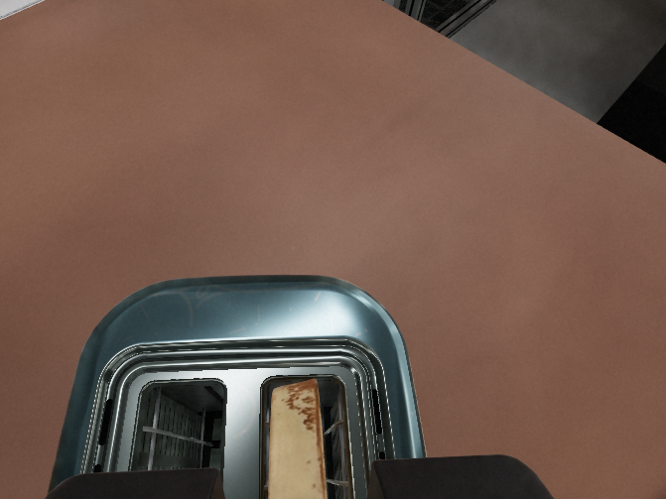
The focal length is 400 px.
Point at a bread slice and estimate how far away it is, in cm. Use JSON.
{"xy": [297, 418], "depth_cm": 14.6}
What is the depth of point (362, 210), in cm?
43.3
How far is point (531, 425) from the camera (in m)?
0.34
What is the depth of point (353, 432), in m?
0.17
